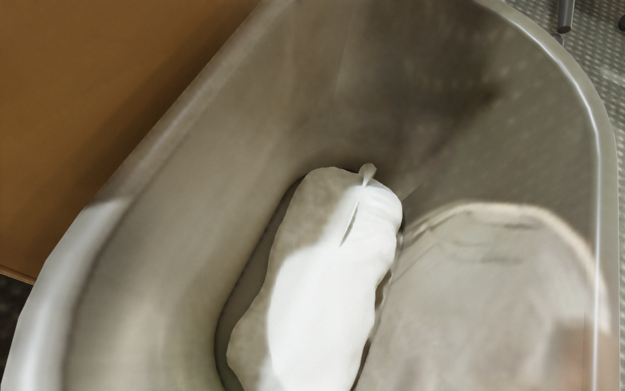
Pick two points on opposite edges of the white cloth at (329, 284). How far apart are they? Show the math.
Physical size ≈ 16.4 cm
Edges: (268, 263), (375, 300)
Size in pixels = √((375 − 268)² + (300 − 263)²) = 113 px
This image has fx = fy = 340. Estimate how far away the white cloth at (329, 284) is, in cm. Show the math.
Depth = focal length × physical size / size in pixels = 340 × 16.4 / 113 = 49.3 cm
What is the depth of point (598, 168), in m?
0.30
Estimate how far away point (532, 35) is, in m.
0.37
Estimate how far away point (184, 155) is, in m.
0.26
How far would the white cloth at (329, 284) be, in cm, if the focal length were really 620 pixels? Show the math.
Depth = focal length × physical size / size in pixels = 620 × 16.4 / 113 = 90.0 cm
